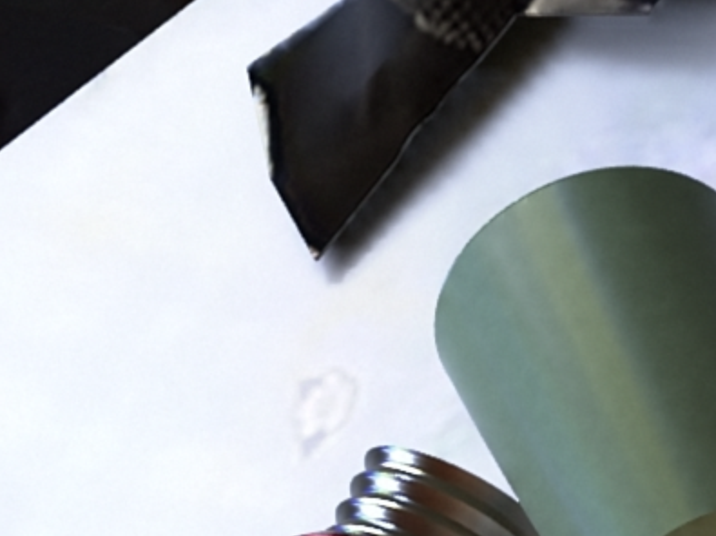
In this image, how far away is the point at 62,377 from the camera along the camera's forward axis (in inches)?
66.59

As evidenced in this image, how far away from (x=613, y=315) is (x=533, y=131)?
17.8 centimetres

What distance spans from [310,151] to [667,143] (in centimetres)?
10.9

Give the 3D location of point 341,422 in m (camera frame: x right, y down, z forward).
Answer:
(-0.004, 0.036, 1.604)

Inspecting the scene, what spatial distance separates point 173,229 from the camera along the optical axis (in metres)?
1.70

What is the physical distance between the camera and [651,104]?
62.90 inches

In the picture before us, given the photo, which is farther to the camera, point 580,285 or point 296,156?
point 296,156

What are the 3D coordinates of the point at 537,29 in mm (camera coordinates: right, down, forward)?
(43, -57, 1646)

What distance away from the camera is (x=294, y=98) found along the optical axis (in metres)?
1.67

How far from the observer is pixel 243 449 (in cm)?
162.3

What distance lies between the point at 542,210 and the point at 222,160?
0.24 metres

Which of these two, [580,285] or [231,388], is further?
[231,388]

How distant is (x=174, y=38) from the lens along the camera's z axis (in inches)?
68.84

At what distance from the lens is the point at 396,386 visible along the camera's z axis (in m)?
1.60

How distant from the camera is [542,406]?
4.753 ft
